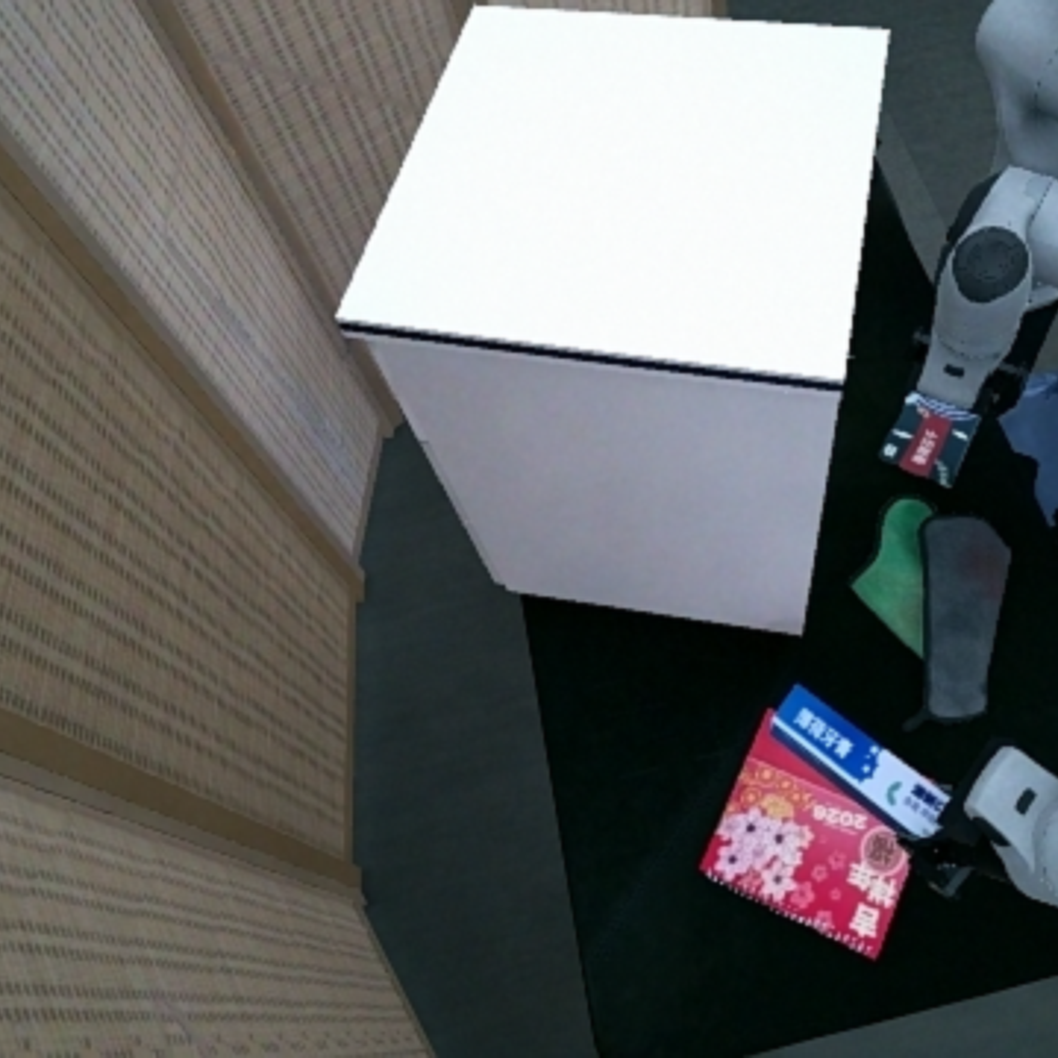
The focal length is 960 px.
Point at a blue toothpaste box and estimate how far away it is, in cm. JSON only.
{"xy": [839, 750], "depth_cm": 95.1}
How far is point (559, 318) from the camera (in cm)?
73.8
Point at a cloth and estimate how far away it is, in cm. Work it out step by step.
Location: (950, 589)
Edges: (870, 605), (996, 626)
Apparent size = sqrt((996 - 870)^2 + (626 - 605)^2) = 128 px
True size ≈ 15.2 cm
Distance = focal length * true size / apparent size = 960 * 15.2 / 128 = 114.0 cm
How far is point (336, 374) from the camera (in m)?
1.993
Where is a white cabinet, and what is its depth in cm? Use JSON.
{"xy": [586, 233], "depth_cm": 77.8}
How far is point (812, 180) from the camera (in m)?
0.789
